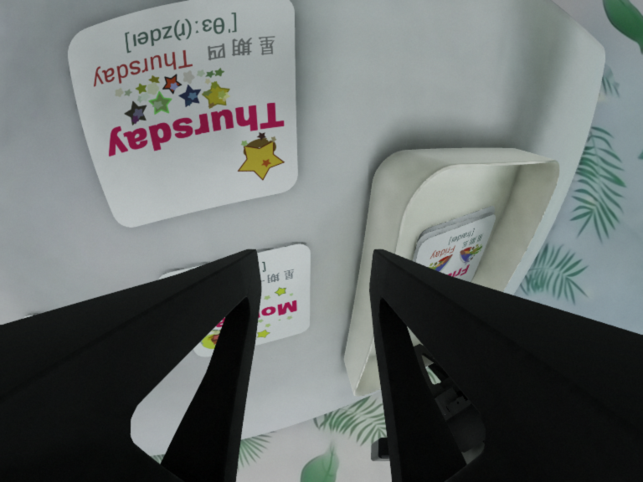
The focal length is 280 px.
Q1. how far apart point (92, 458) and point (279, 285)
a: 24.9 centimeters b: 17.5 centimeters c: 50.3 centimeters d: 35.4 centimeters
A1. b

Q2. Could you figure out which of point (333, 346) and point (330, 256) is farther away?
a: point (330, 256) b: point (333, 346)
A2. b

Q3. what is distance of point (236, 186) to the camera
a: 13.4 centimeters b: 116.5 centimeters c: 56.7 centimeters d: 27.6 centimeters
A3. a

Q4. Quick check: how far is point (204, 5) from point (236, 186)?
a: 8.7 centimeters b: 5.3 centimeters
A4. a

